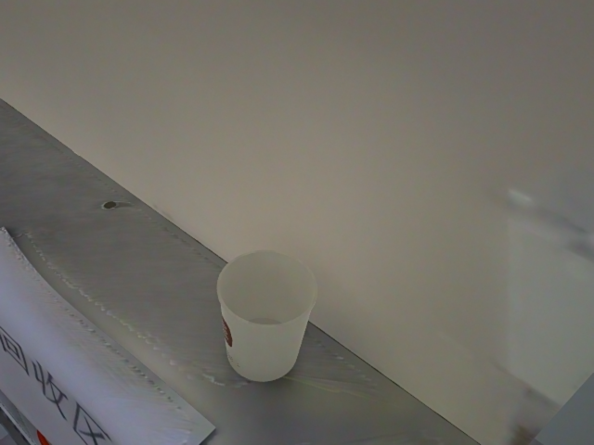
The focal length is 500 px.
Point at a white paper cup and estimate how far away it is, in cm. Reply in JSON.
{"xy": [271, 328], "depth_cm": 33.1}
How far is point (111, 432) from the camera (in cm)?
36.3
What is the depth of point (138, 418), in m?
0.353
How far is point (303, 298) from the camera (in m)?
0.388
